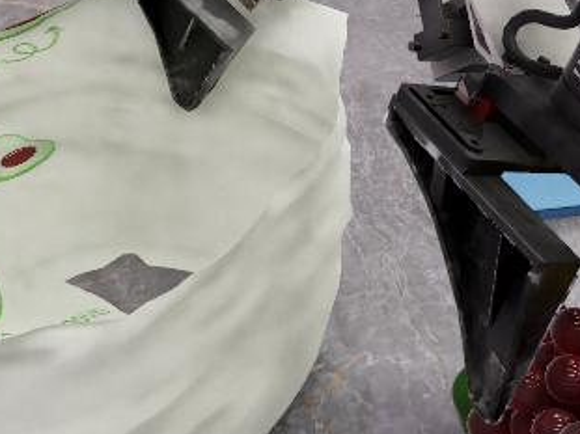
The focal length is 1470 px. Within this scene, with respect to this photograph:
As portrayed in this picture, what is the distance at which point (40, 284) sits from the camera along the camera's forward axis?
2.660ft

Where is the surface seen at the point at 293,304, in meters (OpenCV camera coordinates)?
(0.002, 0.039, 0.661)

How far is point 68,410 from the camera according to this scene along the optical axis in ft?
1.834

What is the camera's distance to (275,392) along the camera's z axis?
0.674 m

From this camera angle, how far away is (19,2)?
1111 millimetres

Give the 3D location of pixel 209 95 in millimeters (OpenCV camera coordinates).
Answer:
(-42, -63, 780)

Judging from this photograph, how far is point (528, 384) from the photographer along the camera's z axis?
560 mm

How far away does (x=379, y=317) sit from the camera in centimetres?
76.4

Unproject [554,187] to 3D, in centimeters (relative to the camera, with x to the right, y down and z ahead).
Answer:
(15.1, -1.7, 82.8)

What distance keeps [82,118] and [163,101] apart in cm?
4.5

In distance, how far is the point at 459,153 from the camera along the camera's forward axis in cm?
52.2

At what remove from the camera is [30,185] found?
31.92 inches

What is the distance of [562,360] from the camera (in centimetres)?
55.3
